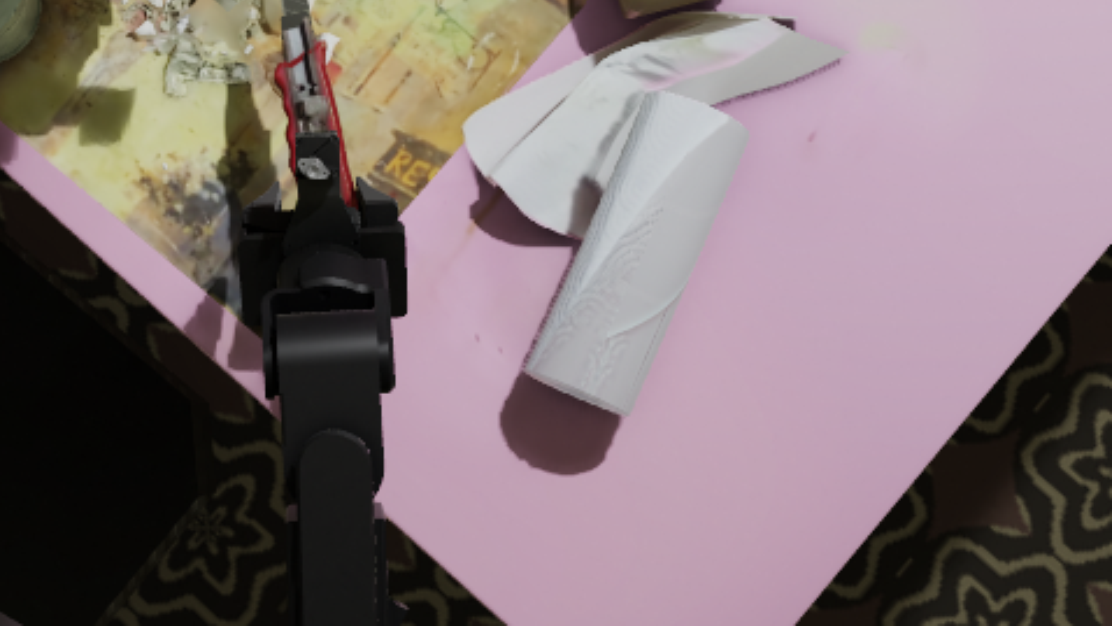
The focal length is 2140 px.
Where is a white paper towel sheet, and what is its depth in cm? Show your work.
Location: (578, 124)
Opposite edges: (505, 192), (758, 14)
Apparent span = √((758 − 505)² + (192 − 14)²) = 309 px
Physical span ≈ 21.8 cm
Distance from the camera = focal length × physical span ÷ apparent span = 2140 × 21.8 ÷ 309 = 151.0 cm
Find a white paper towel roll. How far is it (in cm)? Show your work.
Location: (687, 152)
Opposite edges: (574, 397), (704, 102)
Apparent span = √((704 − 574)² + (397 − 102)²) = 322 px
Physical span ≈ 21.2 cm
Distance from the camera = focal length × physical span ÷ apparent span = 2140 × 21.2 ÷ 322 = 140.9 cm
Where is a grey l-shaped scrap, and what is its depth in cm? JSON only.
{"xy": [180, 75], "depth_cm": 149.2}
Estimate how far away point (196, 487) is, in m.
1.94
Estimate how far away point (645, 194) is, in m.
1.41
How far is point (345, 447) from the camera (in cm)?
119.2
